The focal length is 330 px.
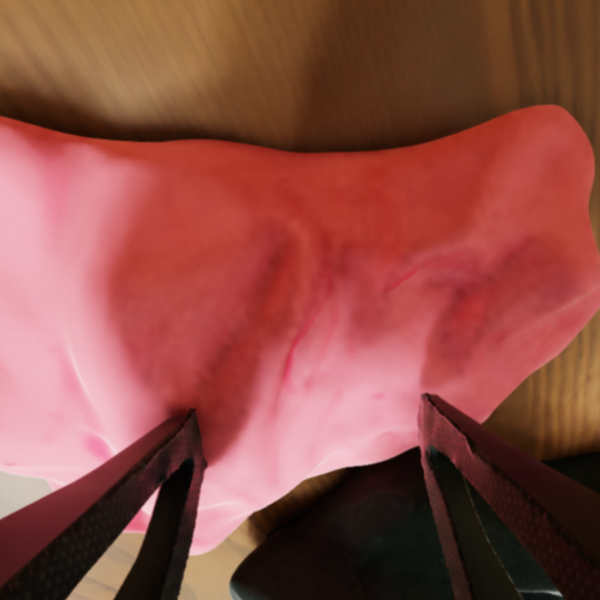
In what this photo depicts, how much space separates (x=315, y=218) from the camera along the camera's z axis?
8.8 centimetres

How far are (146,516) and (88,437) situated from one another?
6.1 centimetres

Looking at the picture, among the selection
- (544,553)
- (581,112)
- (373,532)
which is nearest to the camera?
(544,553)

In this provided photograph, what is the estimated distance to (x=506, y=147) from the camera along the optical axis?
0.081 meters

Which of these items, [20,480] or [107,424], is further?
[20,480]

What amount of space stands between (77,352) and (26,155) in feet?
0.145

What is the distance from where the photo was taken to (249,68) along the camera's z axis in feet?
0.317

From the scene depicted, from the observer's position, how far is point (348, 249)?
8.7cm

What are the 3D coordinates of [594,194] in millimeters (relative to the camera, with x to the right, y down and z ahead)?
(128, -45, 137)

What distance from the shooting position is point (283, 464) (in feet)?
0.375

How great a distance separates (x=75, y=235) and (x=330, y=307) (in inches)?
2.42

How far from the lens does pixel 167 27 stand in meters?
0.090

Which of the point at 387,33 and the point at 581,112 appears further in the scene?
the point at 581,112

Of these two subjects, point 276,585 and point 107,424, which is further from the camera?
point 276,585

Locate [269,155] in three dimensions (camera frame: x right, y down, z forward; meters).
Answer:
(-0.009, -0.044, 0.102)

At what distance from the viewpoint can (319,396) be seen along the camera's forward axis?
10.5 cm

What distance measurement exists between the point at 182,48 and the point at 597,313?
22.0 cm

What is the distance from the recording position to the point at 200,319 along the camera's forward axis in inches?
2.89

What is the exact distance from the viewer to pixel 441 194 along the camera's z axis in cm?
8.3

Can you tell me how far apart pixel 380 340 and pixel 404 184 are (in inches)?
1.70

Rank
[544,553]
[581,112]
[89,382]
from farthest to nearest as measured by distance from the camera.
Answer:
[581,112]
[89,382]
[544,553]

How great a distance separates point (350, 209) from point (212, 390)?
0.061 meters

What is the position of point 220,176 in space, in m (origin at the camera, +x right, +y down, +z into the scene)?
(-0.019, -0.029, 0.081)
